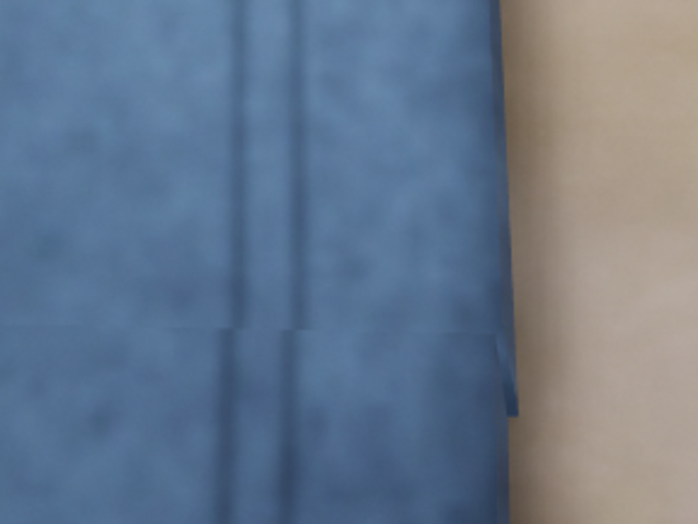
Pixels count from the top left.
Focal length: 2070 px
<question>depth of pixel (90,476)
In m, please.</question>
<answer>0.136 m from the camera.</answer>
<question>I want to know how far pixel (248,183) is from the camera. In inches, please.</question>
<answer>Around 5.6 in.</answer>
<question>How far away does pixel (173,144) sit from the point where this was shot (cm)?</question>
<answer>Looks like 14.4 cm.</answer>
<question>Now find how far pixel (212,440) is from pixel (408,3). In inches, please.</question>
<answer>It comes to 1.4 in.</answer>
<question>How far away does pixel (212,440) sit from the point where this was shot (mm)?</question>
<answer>It's about 137 mm away.</answer>
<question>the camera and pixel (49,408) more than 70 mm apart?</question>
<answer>yes</answer>
